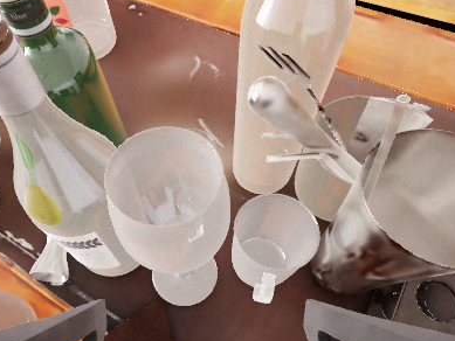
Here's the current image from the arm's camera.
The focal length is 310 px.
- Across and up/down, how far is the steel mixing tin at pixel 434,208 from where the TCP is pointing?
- 7.1 inches right / 0.8 inches up
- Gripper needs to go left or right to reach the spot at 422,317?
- right
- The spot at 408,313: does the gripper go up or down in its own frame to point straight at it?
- down
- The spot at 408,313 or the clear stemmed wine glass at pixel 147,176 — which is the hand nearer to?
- the clear stemmed wine glass at pixel 147,176
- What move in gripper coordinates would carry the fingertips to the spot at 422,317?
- 7.2 inches right / 2.7 inches down / 3.9 inches forward
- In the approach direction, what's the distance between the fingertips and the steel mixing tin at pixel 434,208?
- 4.2 inches
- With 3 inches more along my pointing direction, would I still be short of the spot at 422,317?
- yep
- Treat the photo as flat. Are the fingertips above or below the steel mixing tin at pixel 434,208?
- below
